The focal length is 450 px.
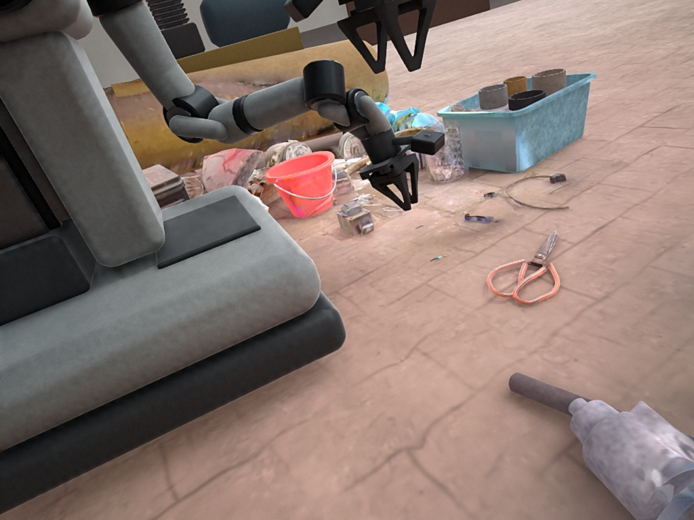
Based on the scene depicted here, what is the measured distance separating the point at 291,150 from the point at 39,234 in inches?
35.48

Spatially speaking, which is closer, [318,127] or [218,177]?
[218,177]

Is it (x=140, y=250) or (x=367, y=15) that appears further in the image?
(x=140, y=250)

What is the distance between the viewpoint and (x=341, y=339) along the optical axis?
0.591 meters

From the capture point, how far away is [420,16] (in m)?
0.490

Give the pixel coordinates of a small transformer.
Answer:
(358, 219)

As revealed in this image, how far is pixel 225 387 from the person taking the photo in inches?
21.41

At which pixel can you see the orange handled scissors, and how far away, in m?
(545, 252), 0.736 m

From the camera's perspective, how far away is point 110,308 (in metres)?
0.540

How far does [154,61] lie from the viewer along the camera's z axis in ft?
2.456

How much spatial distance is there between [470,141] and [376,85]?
52.9 centimetres

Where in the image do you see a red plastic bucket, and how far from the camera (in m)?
(305, 193), 1.121 m

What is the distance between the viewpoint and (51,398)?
1.555 ft

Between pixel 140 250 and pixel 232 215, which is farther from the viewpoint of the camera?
pixel 232 215

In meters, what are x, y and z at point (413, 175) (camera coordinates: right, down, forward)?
(0.116, -0.149, 0.785)

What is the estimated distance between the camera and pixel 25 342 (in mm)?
516

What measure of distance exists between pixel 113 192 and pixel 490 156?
2.858 feet

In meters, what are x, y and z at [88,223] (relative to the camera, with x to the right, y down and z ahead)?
(-0.327, -0.046, 0.568)

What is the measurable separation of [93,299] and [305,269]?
27.8cm

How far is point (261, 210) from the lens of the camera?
0.747 meters
